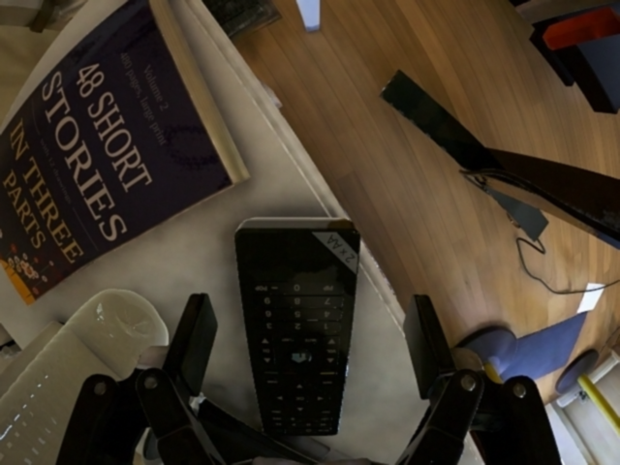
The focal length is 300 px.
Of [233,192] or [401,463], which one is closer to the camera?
[401,463]

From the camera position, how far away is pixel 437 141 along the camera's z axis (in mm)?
608

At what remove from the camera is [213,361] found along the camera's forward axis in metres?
0.18

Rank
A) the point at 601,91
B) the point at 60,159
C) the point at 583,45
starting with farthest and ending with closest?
1. the point at 601,91
2. the point at 583,45
3. the point at 60,159

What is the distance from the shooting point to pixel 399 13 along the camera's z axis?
60.4cm

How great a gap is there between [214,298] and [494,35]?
37.44 inches

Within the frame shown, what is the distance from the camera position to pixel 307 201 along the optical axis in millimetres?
145

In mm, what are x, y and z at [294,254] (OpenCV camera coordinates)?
(-6, 9, 127)

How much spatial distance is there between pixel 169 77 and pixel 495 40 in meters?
0.92

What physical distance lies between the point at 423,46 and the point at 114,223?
81.0cm

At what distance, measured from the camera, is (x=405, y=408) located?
208 millimetres

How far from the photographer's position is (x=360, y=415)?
20.9cm

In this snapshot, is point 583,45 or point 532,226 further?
point 532,226

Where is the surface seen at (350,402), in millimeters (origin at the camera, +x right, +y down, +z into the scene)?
(31, 131, 202)

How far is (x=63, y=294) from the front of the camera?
0.551ft

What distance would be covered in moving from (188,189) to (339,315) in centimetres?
8.9

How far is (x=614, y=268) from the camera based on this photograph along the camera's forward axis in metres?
0.89
